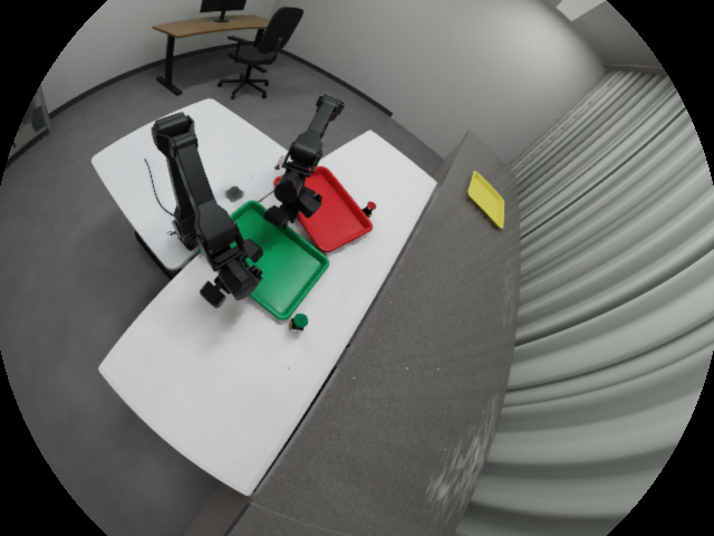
Prompt: From where this photo was taken, how far away is the yellow tray at (481, 192)? Round it. Spell it out.
Response: One hundred forty centimetres

Prompt: Say the depth of the spot at (252, 386). Round it. Spell it out.
Response: Fifty-five centimetres

Prompt: Estimate how far from the lens the spot at (301, 203) is. Round it. Spell it out.
Response: Sixty-five centimetres

Prompt: Estimate the camera's range to the spot at (96, 188). Round it. Spell it out.
Response: One hundred eight centimetres

Prompt: At what distance from the camera does the spot at (447, 226) appear? Round it. Spell it out.
Response: One hundred five centimetres

Prompt: Estimate the true distance between the spot at (77, 277) and the yellow tray at (481, 192). Round it. Spell it out.
Response: Two hundred sixty centimetres

Prompt: Please give distance of the spot at (548, 359) from the spot at (252, 386). Round it. Spell it out.
Response: One hundred five centimetres

